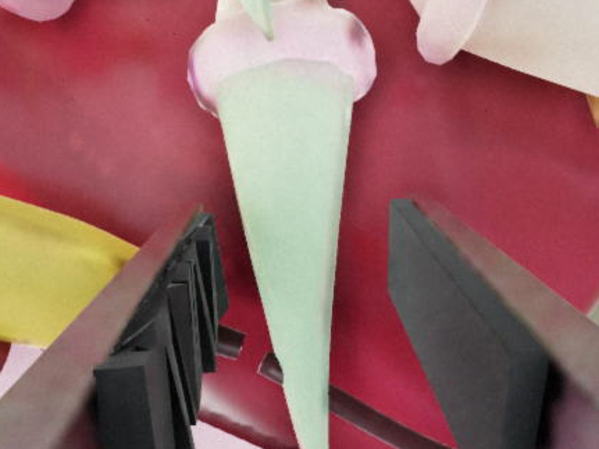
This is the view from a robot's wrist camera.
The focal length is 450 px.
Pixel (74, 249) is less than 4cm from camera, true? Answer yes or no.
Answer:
no
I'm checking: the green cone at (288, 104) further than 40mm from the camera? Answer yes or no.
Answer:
yes
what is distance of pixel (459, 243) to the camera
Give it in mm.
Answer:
I'd estimate 59mm.
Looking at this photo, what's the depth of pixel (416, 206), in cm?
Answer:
The camera is 7.5cm from pixel (416, 206).
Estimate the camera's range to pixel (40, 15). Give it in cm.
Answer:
10.0cm, roughly.
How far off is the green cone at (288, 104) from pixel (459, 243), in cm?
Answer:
The distance is about 3.9cm.
